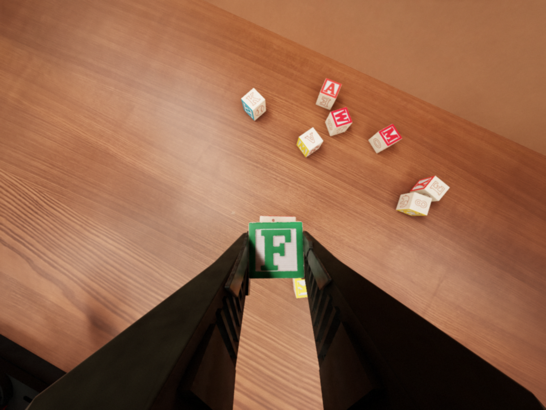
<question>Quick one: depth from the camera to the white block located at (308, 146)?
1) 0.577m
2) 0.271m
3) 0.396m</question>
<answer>2</answer>
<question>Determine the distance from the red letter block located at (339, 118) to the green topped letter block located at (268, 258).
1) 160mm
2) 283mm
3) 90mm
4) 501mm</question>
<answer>2</answer>
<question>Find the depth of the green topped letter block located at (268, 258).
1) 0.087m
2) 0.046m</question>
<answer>1</answer>
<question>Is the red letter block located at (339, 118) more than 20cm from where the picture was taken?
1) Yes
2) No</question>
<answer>1</answer>
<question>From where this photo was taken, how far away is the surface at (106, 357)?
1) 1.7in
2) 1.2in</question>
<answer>2</answer>
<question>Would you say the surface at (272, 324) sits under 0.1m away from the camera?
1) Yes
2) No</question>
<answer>2</answer>
